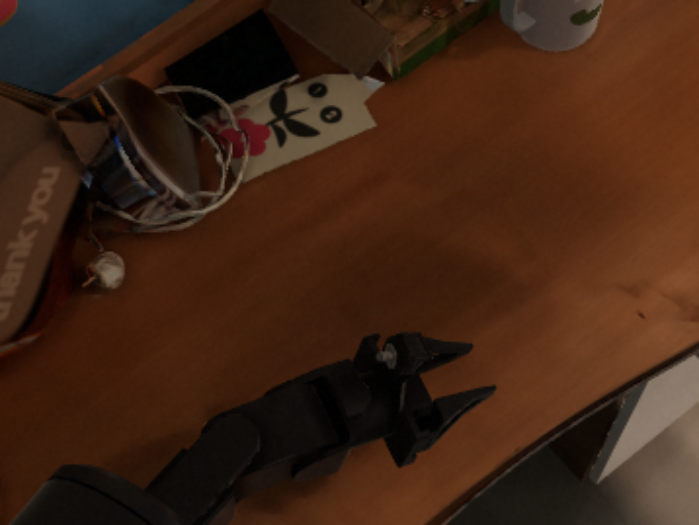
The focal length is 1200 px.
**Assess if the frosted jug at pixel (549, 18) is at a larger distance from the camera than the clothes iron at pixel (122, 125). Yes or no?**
yes

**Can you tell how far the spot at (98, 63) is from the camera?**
Along the camera's viewing axis, the spot at (98, 63) is 137.8cm out.

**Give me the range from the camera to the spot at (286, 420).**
The spot at (286, 420) has a depth from the camera of 98.5cm.

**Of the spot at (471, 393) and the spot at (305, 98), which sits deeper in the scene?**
Seen from the camera, of the spot at (471, 393) and the spot at (305, 98) the further one is the spot at (305, 98).

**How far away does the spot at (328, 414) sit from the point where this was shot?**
In this image, the depth of the spot at (328, 414) is roughly 102.2cm.

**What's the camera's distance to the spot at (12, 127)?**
The spot at (12, 127) is at a depth of 112.7cm.

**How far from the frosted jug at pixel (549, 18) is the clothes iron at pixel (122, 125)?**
The real-world distance between the clothes iron at pixel (122, 125) and the frosted jug at pixel (549, 18) is approximately 49.1cm.

